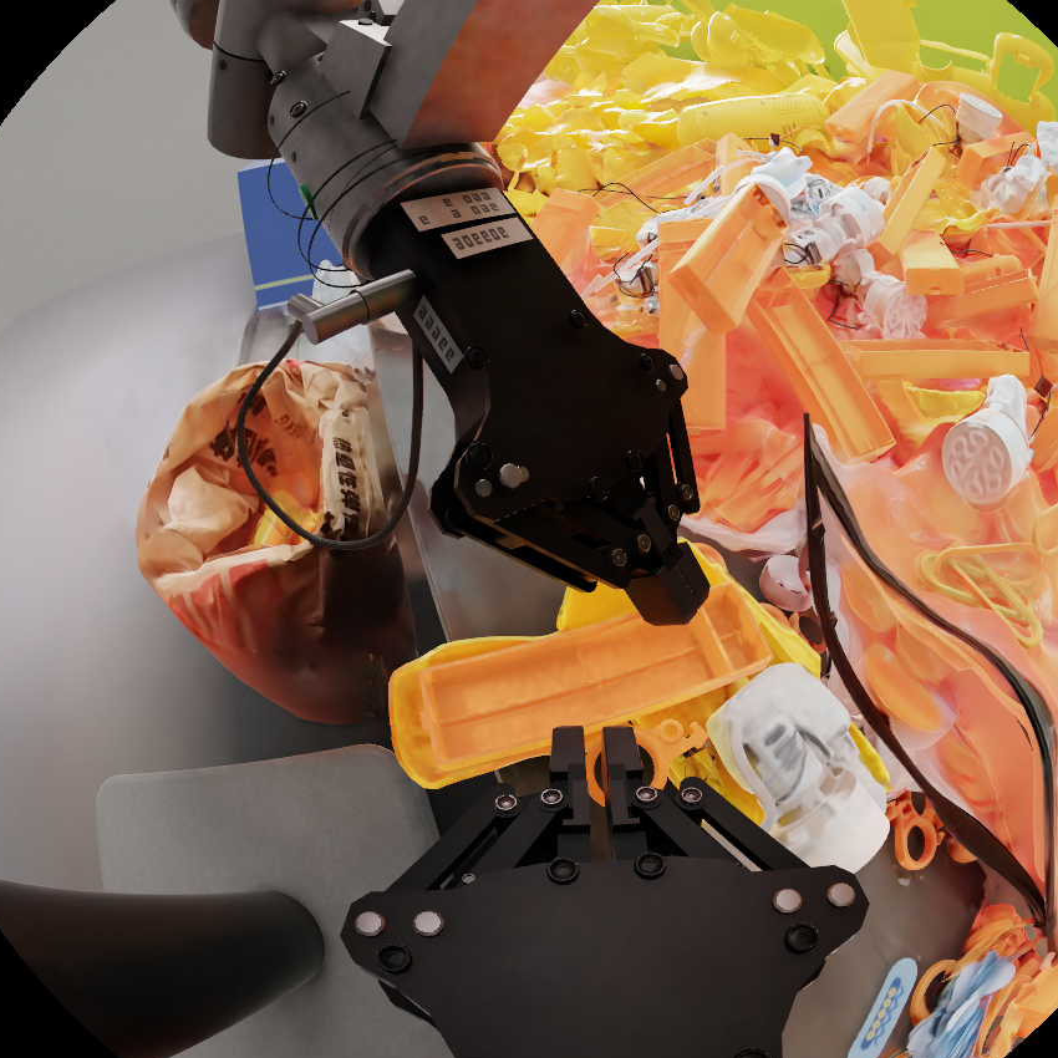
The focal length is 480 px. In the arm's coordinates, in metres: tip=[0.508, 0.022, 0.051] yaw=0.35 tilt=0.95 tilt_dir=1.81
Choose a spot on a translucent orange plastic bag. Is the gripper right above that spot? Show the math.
Translucent orange plastic bag: pixel (1053, 510)
Going straight down, the gripper lands at: (581, 746)
Error right in the picture ≈ 0.183 m
Error up in the picture ≈ 0.047 m
Picture right, in the arm's axes = (cos(yaw), sin(yaw)) = (cos(0.35), sin(0.35)) = (0.939, 0.343)
Picture up, in the arm's axes = (-sin(yaw), cos(yaw)) = (-0.343, 0.939)
Move = error right · picture right + error up · picture up = 0.183 · (0.939, 0.343) + 0.047 · (-0.343, 0.939) = (0.156, 0.107) m
Target = tip + move = (0.508, 0.022) + (0.156, 0.107) = (0.664, 0.129) m
Distance to move = √(0.156² + 0.107²) = 0.189 m
Lined up (within 0.02 m)? 0.189 ≥ 0.02, so no
